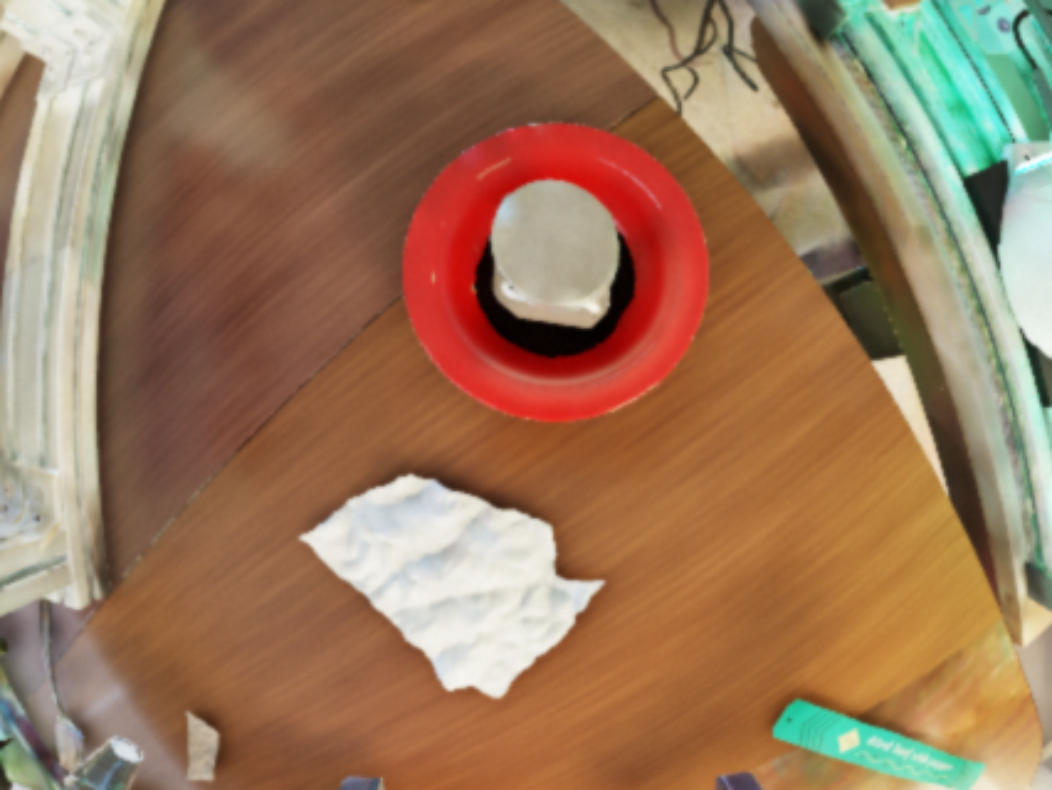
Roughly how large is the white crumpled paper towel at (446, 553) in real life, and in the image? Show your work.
True size ~ 13.3 cm
Edges: (381, 486), (543, 653)
Size in the image = sqrt((543 - 381)**2 + (653 - 486)**2) = 233 px
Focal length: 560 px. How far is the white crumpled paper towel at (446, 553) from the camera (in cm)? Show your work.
Depth = focal length * true size / size in the image = 560 * 13.3 / 233 = 32.0 cm
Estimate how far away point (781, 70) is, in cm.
35.9
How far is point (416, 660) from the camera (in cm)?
32.1
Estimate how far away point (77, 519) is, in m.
0.290
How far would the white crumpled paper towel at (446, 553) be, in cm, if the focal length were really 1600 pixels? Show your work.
Depth = focal length * true size / size in the image = 1600 * 13.3 / 233 = 91.3 cm
